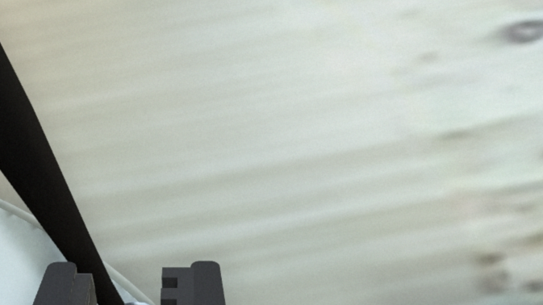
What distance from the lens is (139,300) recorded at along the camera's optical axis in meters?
0.11

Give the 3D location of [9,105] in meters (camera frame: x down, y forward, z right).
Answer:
(-0.006, 0.096, -0.036)

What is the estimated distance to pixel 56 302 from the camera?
0.08 metres

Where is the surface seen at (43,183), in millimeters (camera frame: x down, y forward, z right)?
(4, 95, -31)

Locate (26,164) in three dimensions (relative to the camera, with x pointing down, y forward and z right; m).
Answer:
(0.002, 0.095, -0.033)

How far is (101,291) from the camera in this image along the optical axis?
95 mm

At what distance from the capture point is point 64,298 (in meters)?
0.09

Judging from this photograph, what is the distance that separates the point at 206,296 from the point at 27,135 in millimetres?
33

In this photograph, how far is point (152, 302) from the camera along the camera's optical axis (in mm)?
119

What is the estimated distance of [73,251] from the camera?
9.5 centimetres

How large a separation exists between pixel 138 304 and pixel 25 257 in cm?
2.7

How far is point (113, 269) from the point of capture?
4.69 inches

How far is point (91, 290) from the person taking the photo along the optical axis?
8.9 centimetres

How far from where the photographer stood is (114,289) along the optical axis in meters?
0.10
